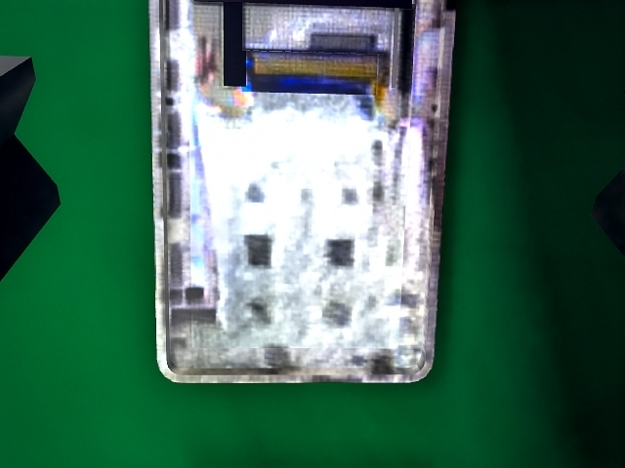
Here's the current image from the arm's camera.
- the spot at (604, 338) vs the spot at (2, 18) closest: spot at (2, 18)
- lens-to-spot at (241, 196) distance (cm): 12.7
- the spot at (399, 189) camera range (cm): 12.9
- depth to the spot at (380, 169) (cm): 12.8
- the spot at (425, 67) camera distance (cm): 12.5
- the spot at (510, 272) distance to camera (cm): 14.2
